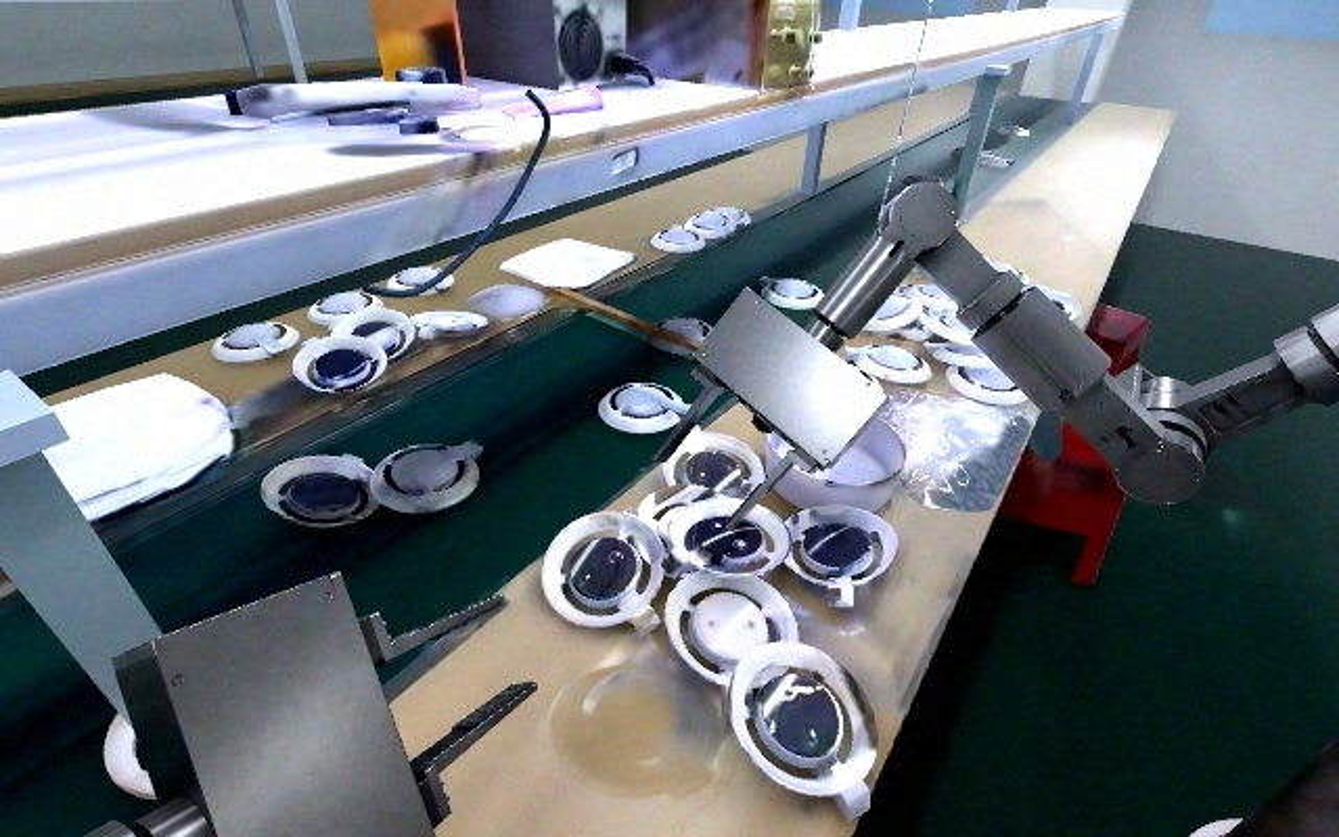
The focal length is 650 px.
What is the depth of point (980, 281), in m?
0.599
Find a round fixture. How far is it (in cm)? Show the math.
Pixel: (783, 720)
Edges: (730, 679), (874, 757)
Size in the image = √((874 - 730)² + (757 - 679)²) = 164 px
Real size ≈ 13.6 cm
Depth = focal length × real size / size in the image = 650 × 13.6 / 164 = 53.9 cm
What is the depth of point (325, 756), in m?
0.295
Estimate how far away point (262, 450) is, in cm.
90.1
